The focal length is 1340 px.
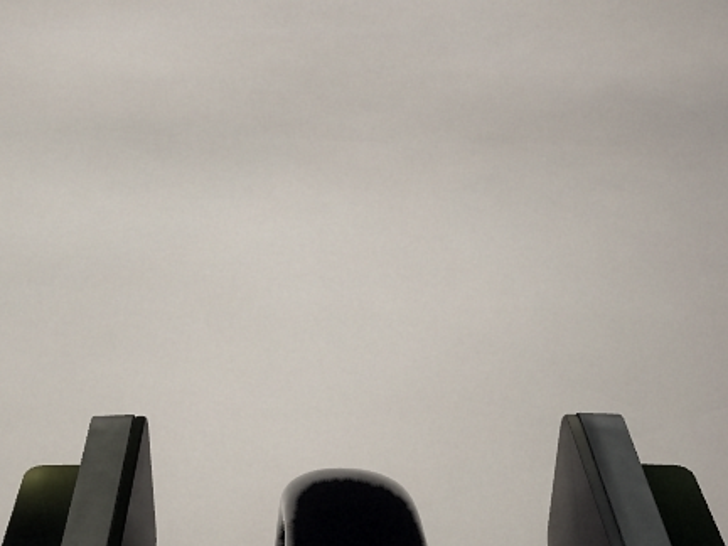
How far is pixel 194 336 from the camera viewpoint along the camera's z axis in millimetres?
388

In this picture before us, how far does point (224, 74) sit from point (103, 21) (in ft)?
0.28

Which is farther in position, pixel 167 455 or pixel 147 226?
pixel 147 226

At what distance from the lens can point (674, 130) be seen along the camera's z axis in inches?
20.13

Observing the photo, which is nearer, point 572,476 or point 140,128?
point 572,476

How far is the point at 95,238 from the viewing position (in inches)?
17.07

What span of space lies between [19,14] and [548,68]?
0.789 feet

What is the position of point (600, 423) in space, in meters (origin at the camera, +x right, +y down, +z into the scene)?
(0.026, 0.017, 0.152)

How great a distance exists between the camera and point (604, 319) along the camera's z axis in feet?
1.31

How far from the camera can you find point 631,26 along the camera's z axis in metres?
0.60

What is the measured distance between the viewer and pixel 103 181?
46.7cm

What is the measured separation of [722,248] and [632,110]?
10.6cm

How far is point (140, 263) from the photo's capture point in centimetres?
42.1

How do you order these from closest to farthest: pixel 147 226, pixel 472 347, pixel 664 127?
pixel 472 347 < pixel 147 226 < pixel 664 127

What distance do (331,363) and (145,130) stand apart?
16.5cm

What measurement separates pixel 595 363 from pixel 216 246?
0.13m

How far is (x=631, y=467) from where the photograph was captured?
0.14 meters

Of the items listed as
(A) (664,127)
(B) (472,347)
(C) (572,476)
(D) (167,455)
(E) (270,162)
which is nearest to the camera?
(C) (572,476)

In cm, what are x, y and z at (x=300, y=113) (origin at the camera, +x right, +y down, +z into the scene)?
(-2.4, -6.2, 51.8)

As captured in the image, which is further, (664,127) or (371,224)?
(664,127)

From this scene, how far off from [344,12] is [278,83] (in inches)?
3.36

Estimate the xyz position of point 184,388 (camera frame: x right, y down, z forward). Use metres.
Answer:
(-0.049, 0.032, 0.366)

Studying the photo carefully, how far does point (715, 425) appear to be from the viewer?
1.176 ft
